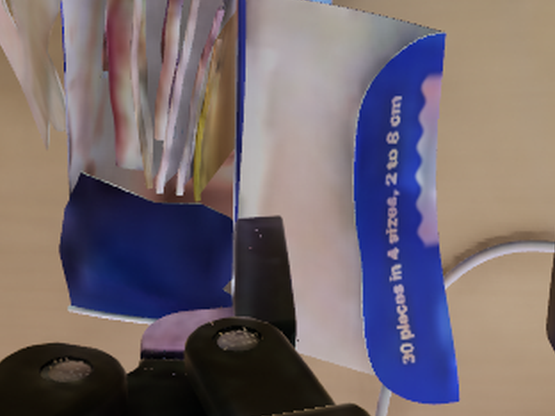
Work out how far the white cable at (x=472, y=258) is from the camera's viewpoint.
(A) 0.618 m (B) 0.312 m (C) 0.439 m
B
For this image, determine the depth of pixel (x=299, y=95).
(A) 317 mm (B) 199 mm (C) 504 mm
B
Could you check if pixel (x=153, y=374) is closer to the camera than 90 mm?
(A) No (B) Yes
A
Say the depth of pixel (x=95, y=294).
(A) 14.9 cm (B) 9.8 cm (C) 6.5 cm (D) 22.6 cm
D
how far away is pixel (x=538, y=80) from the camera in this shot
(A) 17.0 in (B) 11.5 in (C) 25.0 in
B
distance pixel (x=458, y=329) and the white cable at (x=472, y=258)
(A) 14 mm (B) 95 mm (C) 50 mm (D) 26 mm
D
